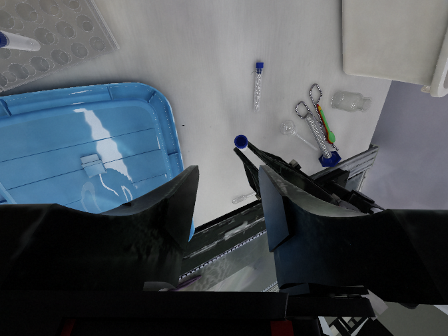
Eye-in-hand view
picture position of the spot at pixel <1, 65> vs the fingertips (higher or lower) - Higher
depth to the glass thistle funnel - 42.4 centimeters
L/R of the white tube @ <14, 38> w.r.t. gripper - Left
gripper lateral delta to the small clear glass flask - Right 28.3 centimeters
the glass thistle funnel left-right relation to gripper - Right
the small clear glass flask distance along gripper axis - 27.8 centimeters
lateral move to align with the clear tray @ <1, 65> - Left 21.0 centimeters
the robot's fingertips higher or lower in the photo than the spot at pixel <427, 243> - Higher
